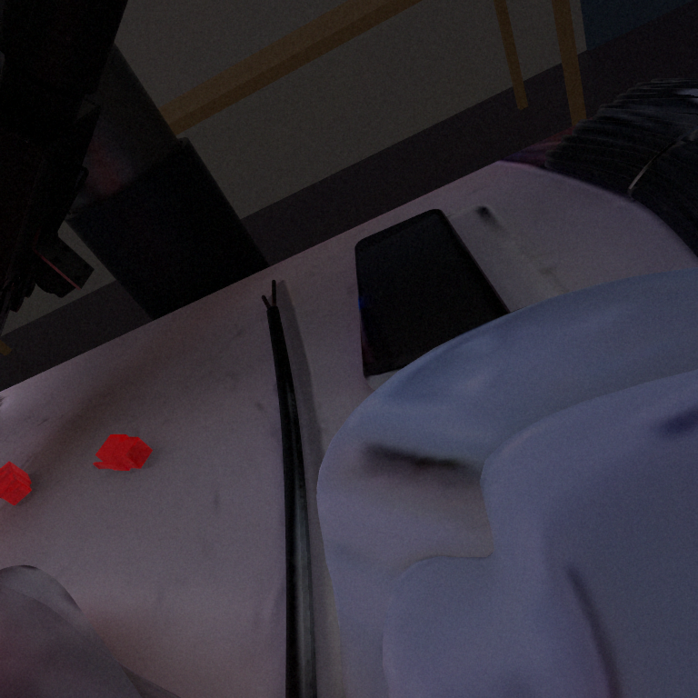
Which is more close to camera, the loose red housing near (121, 458) or the single black cable near (306, 671)?
Answer: The single black cable
What is the longest measurement of the loose red housing near (121, 458)? (in cm)
Answer: Roughly 3.4 cm
Looking at the picture, what's the actual width of the loose red housing near (121, 458)? (in cm)
Answer: Roughly 2.4 cm
